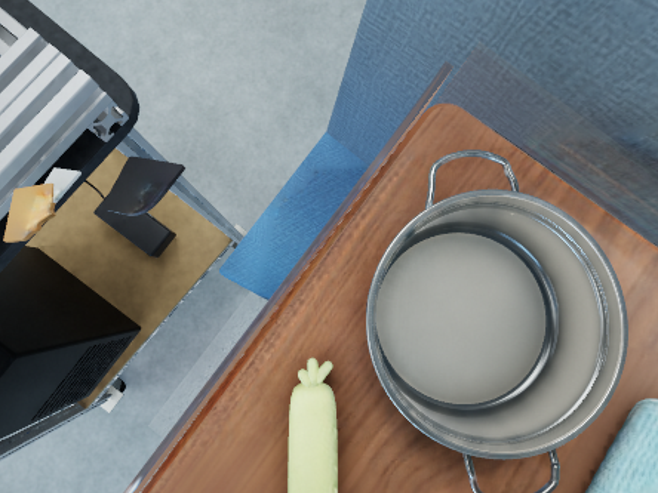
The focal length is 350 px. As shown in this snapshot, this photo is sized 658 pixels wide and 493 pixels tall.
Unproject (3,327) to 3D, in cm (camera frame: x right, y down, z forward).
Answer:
(-37.0, 9.4, 36.7)

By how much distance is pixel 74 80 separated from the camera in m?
0.16

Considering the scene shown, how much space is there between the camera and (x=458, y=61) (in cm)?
24.1

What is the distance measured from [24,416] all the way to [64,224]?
1.190 feet

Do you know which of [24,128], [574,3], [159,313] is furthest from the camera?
[159,313]

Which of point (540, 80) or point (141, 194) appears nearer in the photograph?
point (141, 194)

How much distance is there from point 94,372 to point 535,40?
0.70m

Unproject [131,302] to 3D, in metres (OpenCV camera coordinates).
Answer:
(-0.384, 0.111, 0.640)

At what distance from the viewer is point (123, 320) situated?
0.60 metres

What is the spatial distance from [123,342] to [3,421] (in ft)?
0.65

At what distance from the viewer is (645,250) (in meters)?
0.18

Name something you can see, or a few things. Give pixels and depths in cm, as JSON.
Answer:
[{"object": "silver metal bowl", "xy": [517, 311], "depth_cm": 16.6}]

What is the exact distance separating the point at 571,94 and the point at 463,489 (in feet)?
0.73

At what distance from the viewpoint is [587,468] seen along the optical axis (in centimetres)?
16.0

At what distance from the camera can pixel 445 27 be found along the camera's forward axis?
0.23 metres

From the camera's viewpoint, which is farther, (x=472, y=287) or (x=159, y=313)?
(x=159, y=313)

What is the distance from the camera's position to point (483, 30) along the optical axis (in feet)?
0.72

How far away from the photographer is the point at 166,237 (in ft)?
2.07
